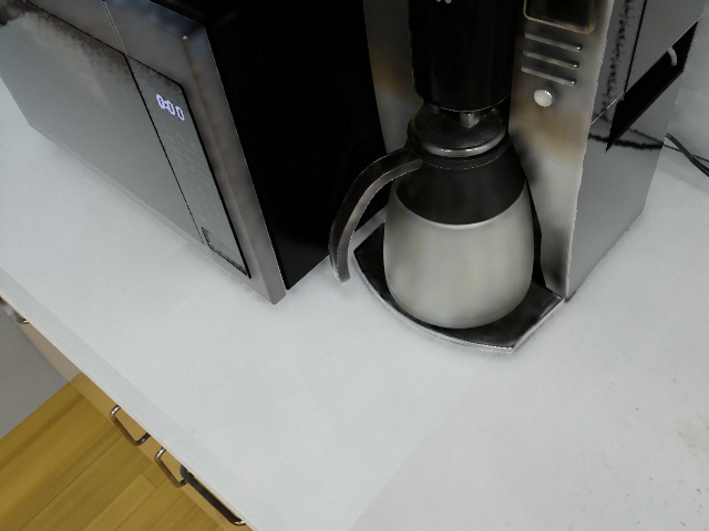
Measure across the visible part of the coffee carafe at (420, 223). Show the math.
Real size ~ 18.1 cm
Edge pixels: (331, 227), (532, 220)
Apparent size = sqrt((532 - 331)**2 + (227 - 220)**2) = 201 px
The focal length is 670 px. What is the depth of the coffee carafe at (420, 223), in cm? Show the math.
Distance = focal length * real size / apparent size = 670 * 18.1 / 201 = 60.3 cm
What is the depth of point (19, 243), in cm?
82.0
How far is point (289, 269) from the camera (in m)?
0.669
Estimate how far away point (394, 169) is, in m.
0.545
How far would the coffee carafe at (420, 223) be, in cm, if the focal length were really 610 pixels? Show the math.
Distance = focal length * real size / apparent size = 610 * 18.1 / 201 = 54.9 cm
